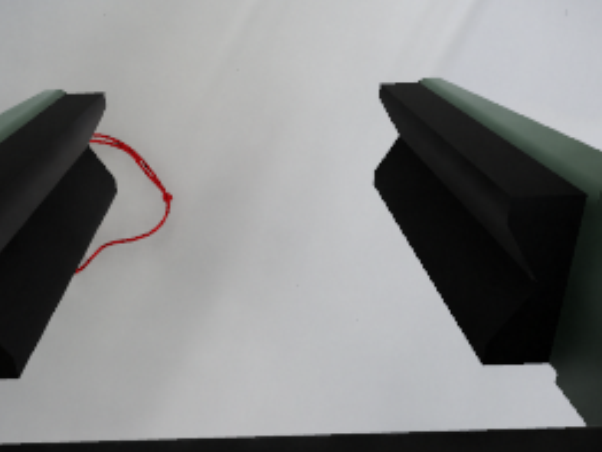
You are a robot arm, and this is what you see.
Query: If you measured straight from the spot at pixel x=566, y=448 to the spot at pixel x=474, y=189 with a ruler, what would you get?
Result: Looks like 3.7 centimeters.
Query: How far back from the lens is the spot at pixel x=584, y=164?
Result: Looks like 5.8 centimeters.
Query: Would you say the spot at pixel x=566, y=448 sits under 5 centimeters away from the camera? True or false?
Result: true
